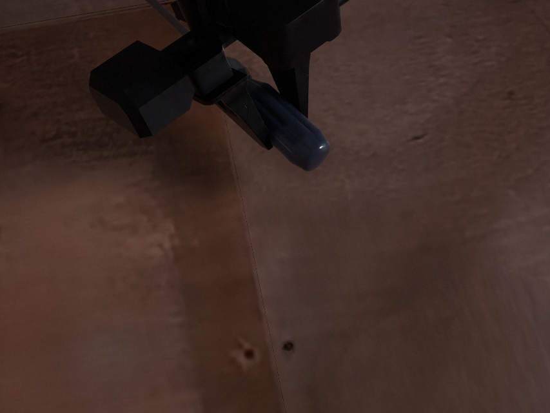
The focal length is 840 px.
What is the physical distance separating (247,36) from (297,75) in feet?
0.285

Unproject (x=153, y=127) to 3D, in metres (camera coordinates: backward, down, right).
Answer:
(-0.451, -0.043, -0.066)

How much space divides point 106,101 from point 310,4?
129mm

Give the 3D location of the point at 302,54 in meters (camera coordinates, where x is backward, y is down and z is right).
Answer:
(-0.433, -0.079, 0.014)

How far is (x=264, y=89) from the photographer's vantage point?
0.537m

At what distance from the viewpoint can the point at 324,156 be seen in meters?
0.525

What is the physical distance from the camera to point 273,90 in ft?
1.762

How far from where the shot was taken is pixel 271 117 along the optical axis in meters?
0.527

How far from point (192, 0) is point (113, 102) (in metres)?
0.071

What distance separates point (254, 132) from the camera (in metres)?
0.519

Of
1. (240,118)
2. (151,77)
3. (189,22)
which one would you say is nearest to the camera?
(151,77)

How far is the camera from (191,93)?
1.499 ft

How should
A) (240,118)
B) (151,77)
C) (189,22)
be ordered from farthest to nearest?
(240,118) → (189,22) → (151,77)

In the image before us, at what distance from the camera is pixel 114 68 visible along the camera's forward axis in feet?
1.532

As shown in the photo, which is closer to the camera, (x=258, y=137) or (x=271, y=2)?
(x=271, y=2)

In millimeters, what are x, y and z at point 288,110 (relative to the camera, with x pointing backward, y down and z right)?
(-529, -61, 9)

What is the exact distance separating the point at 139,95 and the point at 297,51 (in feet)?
0.286

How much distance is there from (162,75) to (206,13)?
0.133 feet

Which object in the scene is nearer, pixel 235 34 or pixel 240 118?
pixel 235 34

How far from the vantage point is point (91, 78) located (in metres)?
0.473

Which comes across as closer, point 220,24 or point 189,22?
point 220,24

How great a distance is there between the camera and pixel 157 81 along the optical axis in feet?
1.468
